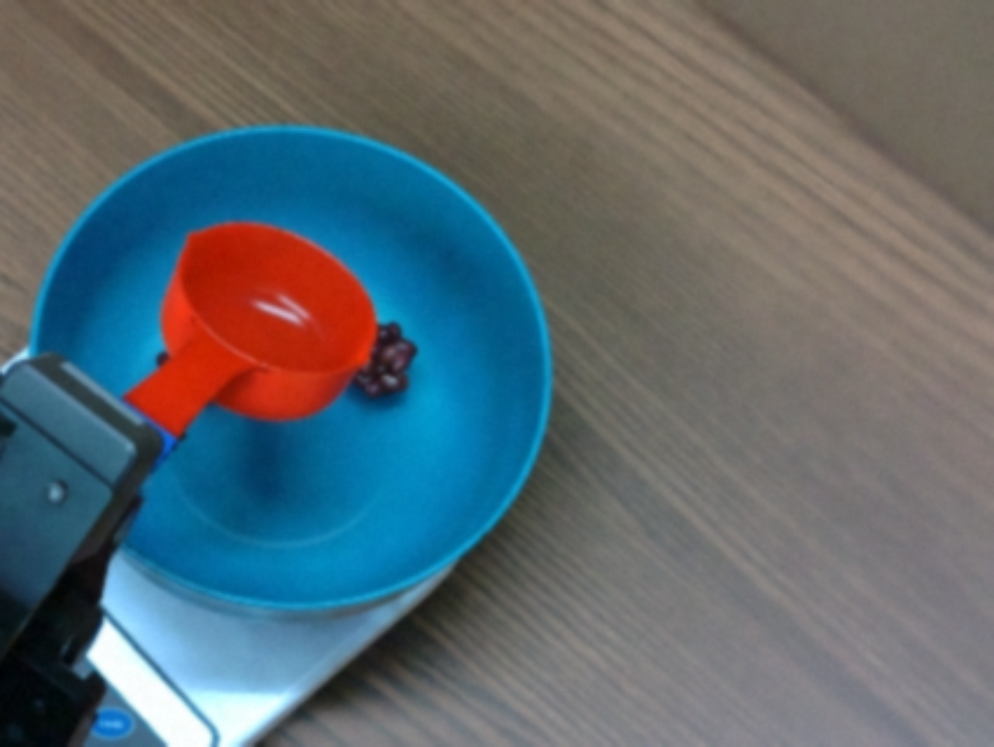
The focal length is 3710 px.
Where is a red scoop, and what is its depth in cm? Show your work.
Location: (232, 323)
Edges: (196, 231), (270, 419)
Span in the image = sqrt((270 - 196)^2 + (419 - 231)^2) = 202 px
Real span: about 6.4 cm
Distance = focal length * real span / span in the image = 3710 * 6.4 / 202 = 117.5 cm
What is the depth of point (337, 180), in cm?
123.5
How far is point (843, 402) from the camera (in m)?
1.315
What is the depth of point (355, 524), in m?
1.235
